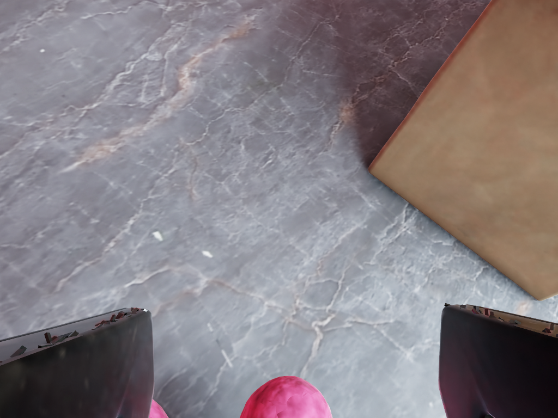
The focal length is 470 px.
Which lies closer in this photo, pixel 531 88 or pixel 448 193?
pixel 531 88

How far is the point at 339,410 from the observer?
240 millimetres

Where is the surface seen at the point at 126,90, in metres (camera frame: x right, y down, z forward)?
(-0.098, -0.076, 0.302)

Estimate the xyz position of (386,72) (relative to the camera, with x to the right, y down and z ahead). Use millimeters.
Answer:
(81, -104, 354)

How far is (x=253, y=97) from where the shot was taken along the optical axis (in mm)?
319

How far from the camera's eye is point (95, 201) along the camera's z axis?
26.4 centimetres

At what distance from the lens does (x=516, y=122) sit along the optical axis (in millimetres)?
217

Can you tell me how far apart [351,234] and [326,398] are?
0.314 feet

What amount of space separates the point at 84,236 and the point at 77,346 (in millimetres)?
226

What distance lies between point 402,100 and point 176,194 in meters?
0.180

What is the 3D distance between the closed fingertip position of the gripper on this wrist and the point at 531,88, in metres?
0.181

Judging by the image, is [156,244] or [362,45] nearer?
[156,244]

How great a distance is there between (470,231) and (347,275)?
81 mm

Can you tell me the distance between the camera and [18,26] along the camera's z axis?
30.8cm

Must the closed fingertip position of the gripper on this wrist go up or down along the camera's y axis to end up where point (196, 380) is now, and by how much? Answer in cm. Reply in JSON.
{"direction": "down", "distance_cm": 6.3}

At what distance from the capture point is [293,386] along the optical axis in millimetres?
157

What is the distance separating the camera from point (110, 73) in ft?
1.001

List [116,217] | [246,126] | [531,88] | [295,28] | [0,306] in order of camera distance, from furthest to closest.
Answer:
[295,28] → [246,126] → [116,217] → [0,306] → [531,88]

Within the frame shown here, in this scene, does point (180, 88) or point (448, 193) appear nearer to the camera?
point (448, 193)

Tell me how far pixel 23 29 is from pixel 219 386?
0.259m

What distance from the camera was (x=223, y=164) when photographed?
29.1 centimetres

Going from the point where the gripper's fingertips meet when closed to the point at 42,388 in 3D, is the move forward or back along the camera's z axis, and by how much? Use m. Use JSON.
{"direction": "back", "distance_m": 0.035}

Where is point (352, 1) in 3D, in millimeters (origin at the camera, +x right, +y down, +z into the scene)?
(60, -170, 383)

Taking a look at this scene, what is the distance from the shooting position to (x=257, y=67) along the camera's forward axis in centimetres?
33.2

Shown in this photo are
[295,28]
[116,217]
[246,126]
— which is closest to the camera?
[116,217]

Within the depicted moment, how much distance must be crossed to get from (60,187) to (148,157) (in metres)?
0.052

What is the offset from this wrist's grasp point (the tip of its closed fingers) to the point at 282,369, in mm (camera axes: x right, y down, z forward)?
(-1, 61, 169)
